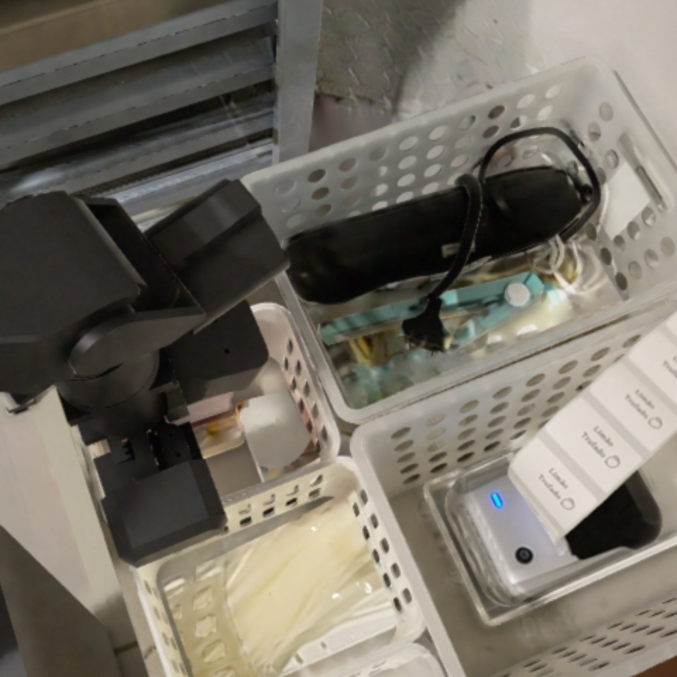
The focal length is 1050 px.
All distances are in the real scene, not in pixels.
How far off is the spot at (611, 281) from the spot at (392, 487)? Use a full sentence.
The Euclidean distance from the spot at (392, 487) to the spot at (611, 281) measures 244 mm.
How much is the distance from the teal strip at (499, 302) to the spot at (24, 177)? Use a full sentence.
Taking depth into account, the teal strip at (499, 302) and the spot at (24, 177) are 562 mm apart.
Checking: how far is the teal strip at (499, 302) from my camera right now? Use a full sentence.
The teal strip at (499, 302) sits 775 mm from the camera.
